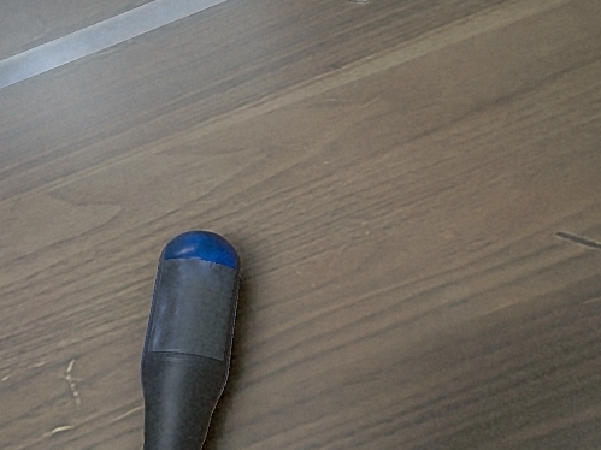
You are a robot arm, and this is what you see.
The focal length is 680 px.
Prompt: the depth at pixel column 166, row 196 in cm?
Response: 31.4 cm

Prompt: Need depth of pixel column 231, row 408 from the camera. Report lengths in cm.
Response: 26.9 cm

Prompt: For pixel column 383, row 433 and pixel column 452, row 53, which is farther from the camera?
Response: Pixel column 452, row 53

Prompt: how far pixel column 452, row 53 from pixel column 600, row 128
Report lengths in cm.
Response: 7.4 cm

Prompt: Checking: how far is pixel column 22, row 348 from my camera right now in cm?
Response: 29.4 cm

